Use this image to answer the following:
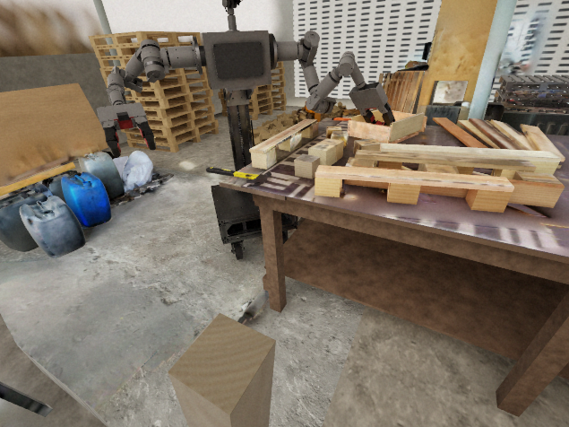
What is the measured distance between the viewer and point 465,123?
1.682 metres

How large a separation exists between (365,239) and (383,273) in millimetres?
298

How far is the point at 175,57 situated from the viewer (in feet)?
4.259

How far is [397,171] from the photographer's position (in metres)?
0.927

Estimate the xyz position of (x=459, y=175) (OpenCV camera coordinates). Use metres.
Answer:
(0.568, -0.123, 0.882)

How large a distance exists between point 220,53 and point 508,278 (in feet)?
5.908

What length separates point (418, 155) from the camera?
105.1cm

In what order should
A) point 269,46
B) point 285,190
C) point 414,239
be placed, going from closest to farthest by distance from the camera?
point 414,239 → point 285,190 → point 269,46

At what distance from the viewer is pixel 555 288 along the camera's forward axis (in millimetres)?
1297

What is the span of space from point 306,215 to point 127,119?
842 millimetres

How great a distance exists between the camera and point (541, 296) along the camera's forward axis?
126.0cm

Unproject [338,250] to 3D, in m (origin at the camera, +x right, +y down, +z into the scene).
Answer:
(0.319, 0.221, 1.602)

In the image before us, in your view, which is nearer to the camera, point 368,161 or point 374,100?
point 368,161

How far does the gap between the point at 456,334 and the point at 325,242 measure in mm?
783

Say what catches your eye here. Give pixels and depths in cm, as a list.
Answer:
- wooden pallet runner (406, 192): 89.6 cm

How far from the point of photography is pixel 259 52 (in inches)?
53.37

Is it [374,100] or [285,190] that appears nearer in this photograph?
[285,190]

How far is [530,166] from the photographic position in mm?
909
